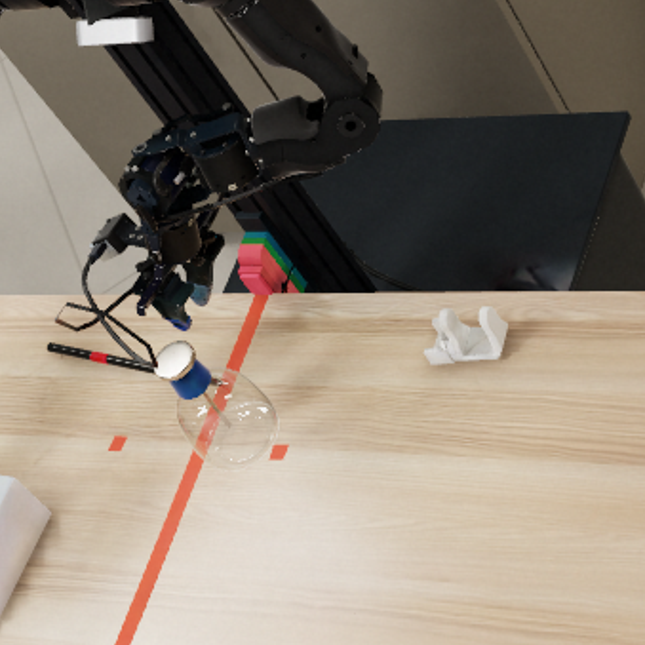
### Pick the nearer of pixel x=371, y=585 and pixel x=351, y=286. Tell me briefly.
Pixel x=371, y=585 is closest.

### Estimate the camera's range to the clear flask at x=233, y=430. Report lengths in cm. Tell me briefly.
The camera is 209 cm from the clear flask at x=233, y=430.

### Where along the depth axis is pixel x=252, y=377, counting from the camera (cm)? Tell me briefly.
Close to 222 cm.

